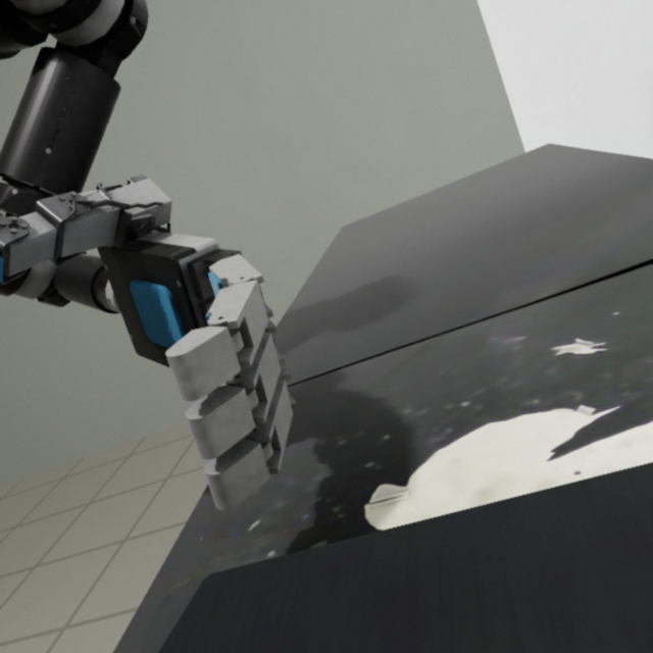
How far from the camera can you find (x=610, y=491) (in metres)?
0.247

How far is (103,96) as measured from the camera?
57.1cm

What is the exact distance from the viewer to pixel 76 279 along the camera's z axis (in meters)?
0.538

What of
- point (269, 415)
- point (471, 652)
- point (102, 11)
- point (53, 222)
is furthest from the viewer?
point (102, 11)

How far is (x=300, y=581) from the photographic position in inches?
10.79

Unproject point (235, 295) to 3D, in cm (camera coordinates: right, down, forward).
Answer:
(-5.0, -1.7, 33.0)

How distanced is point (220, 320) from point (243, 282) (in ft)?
0.176

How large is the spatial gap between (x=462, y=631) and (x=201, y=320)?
0.912 ft

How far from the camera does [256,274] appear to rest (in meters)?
0.355

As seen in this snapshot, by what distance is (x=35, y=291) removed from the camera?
57.9cm

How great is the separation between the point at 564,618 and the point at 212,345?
18.0 cm

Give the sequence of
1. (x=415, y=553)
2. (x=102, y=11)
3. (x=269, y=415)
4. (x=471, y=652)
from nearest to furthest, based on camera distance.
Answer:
(x=471, y=652), (x=415, y=553), (x=269, y=415), (x=102, y=11)

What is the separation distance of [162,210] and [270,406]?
0.196 metres

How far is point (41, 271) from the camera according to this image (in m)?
0.570

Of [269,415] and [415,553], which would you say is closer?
[415,553]

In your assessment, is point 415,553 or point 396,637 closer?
point 396,637

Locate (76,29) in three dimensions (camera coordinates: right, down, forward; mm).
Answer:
(-222, -263, 538)

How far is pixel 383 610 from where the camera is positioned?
0.236 meters

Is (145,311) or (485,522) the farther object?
(145,311)

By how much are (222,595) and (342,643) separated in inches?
3.19

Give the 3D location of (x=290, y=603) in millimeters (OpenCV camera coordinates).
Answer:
(-16, 120, 262)

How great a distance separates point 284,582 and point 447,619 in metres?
0.087

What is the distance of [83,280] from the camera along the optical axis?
1.736ft
